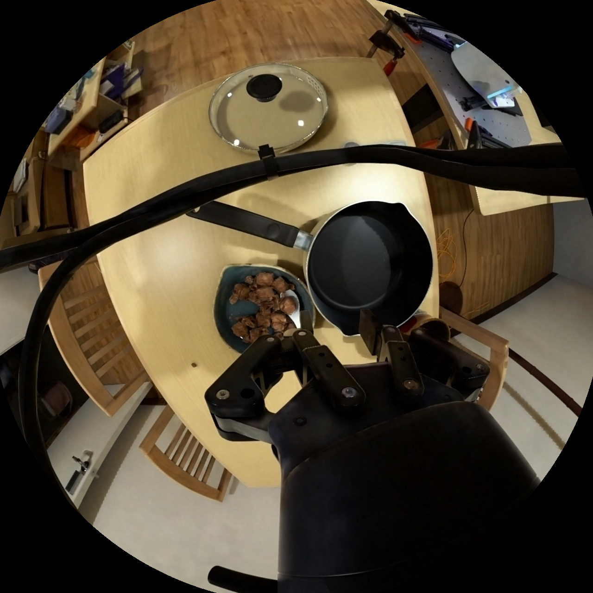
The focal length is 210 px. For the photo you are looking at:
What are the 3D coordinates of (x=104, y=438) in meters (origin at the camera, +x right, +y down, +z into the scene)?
(-1.266, 0.937, 0.741)

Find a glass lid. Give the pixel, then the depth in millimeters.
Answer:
[245,119], 244 millimeters

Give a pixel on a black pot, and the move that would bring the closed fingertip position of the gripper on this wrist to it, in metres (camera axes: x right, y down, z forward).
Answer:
(384, 281), offset (0.137, -0.047, 0.211)

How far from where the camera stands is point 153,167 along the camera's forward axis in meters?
0.294

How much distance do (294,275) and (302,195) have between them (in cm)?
14.0

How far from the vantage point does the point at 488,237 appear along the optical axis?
1105mm

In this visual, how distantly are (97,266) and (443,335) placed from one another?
1936mm

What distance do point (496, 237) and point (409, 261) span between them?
5.342 ft

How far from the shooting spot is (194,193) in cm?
6.2

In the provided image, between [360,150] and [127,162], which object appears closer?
[360,150]

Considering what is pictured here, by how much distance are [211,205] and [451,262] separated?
149.4cm

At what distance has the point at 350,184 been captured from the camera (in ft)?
1.071

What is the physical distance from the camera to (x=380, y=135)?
0.294 meters

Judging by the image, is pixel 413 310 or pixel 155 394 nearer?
pixel 413 310

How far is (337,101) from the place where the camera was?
27.1cm

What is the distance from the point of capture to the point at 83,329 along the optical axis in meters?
0.395

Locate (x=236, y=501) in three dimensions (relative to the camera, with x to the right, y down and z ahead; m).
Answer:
(-0.270, 0.922, 0.604)

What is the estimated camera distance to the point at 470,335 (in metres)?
0.476

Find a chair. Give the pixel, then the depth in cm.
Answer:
(99, 395), 38.0 cm

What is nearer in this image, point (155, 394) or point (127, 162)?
point (127, 162)
